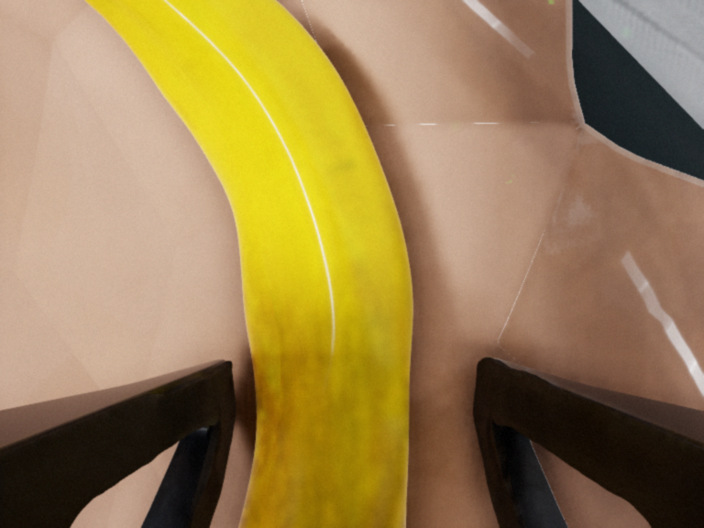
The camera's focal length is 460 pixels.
Going straight from the surface at (82, 312) to the yellow fruit near (315, 310) covers 5.8cm.
Along the camera's viewing axis, the yellow fruit near (315, 310) is 8.1cm out.
The straight-line distance between the surface at (538, 148) and the surface at (573, 160) is 0.8cm.
